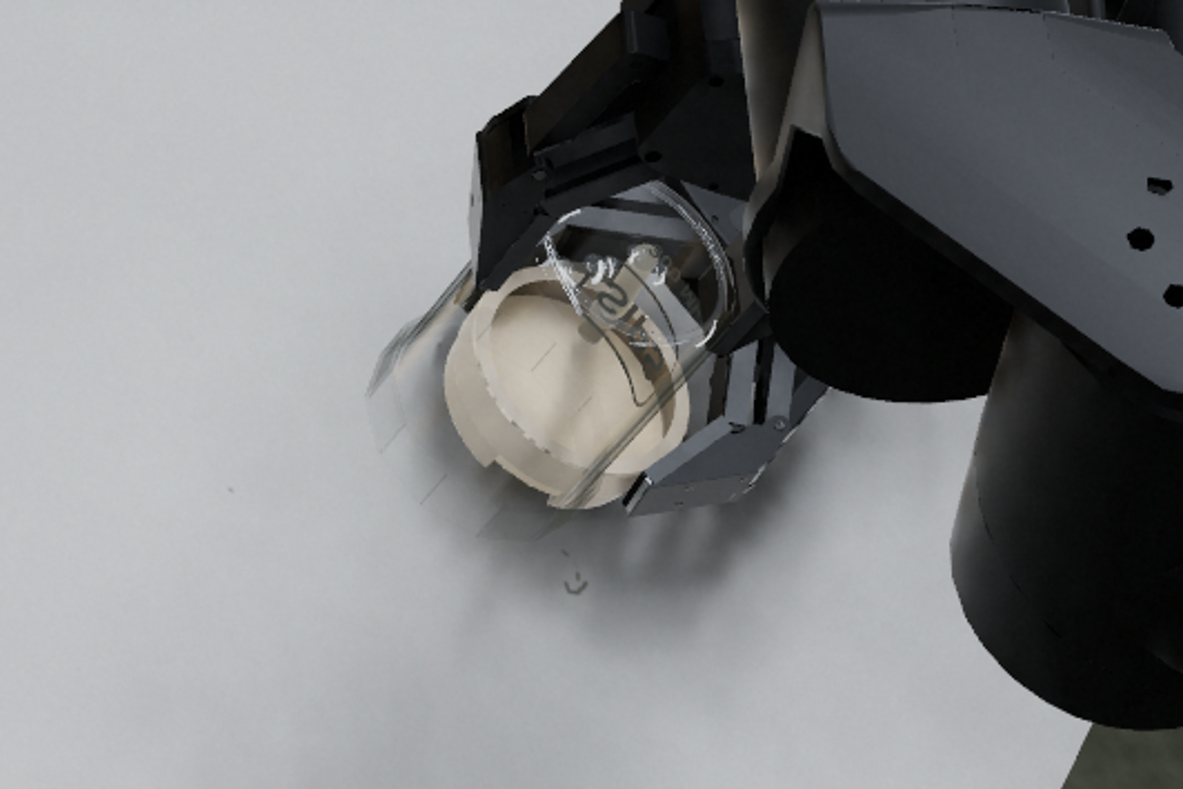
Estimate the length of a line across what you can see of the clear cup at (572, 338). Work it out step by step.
Real span ≈ 11.9 cm
Edge pixels: (413, 497), (698, 213)
Apparent span = √((698 − 413)² + (497 − 213)²) = 402 px
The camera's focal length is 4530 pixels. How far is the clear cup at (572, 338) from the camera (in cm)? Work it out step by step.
Depth = focal length × real span / apparent span = 4530 × 11.9 / 402 = 134.1 cm
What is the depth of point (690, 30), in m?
1.224
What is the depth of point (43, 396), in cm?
145.9
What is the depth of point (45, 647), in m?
1.399
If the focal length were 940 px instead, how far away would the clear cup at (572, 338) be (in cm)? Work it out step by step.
Depth = focal length × real span / apparent span = 940 × 11.9 / 402 = 27.8 cm
